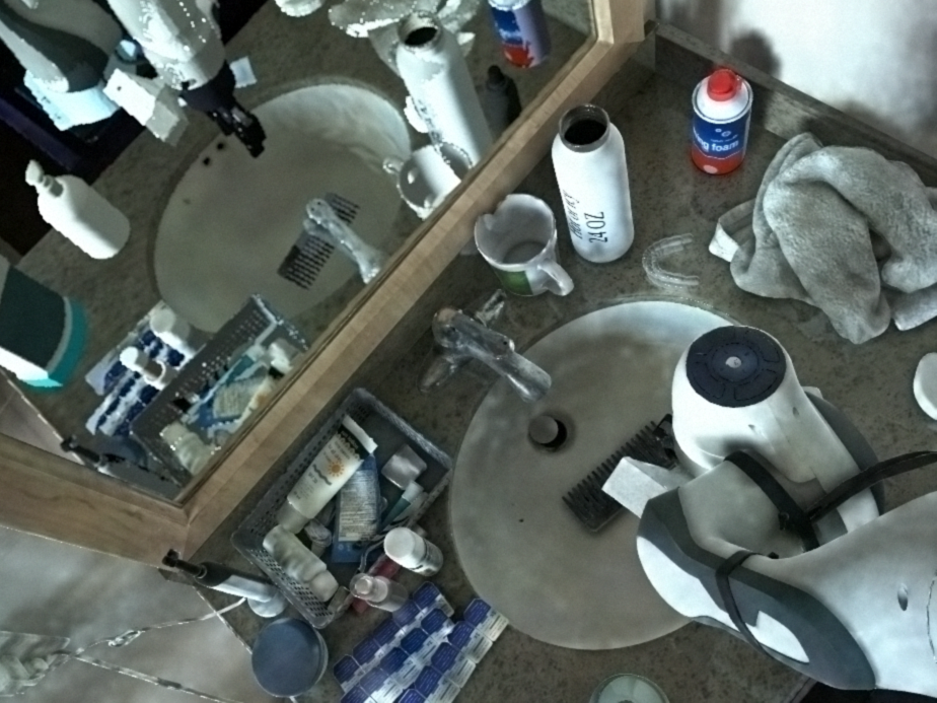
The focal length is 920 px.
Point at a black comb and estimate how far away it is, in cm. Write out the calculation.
Pixel: (598, 516)
Opposite edges: (577, 484), (608, 521)
Apparent span = √((608 − 577)² + (521 − 484)²) = 48 px
Actual span ≈ 6.1 cm
Depth = focal length × actual span ÷ apparent span = 920 × 6.1 ÷ 48 = 116.9 cm
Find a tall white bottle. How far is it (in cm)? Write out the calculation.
Pixel: (591, 138)
Opposite edges: (559, 189), (627, 176)
Apparent span = √((627 − 559)² + (189 − 176)²) = 69 px
Actual span ≈ 7.1 cm
Depth = focal length × actual span ÷ apparent span = 920 × 7.1 ÷ 69 = 94.7 cm
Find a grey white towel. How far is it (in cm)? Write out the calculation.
Pixel: (812, 212)
Opposite edges: (809, 304), (882, 155)
Apparent span = √((882 − 809)² + (304 − 155)²) = 166 px
Actual span ≈ 17.1 cm
Depth = focal length × actual span ÷ apparent span = 920 × 17.1 ÷ 166 = 94.8 cm
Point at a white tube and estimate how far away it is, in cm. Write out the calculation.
Pixel: (335, 468)
Opposite edges: (294, 508), (363, 429)
Apparent span = √((363 − 294)² + (508 − 429)²) = 105 px
Actual span ≈ 11.7 cm
Depth = focal length × actual span ÷ apparent span = 920 × 11.7 ÷ 105 = 102.5 cm
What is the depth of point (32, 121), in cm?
58.2
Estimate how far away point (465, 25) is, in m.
0.86
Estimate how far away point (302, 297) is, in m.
0.92
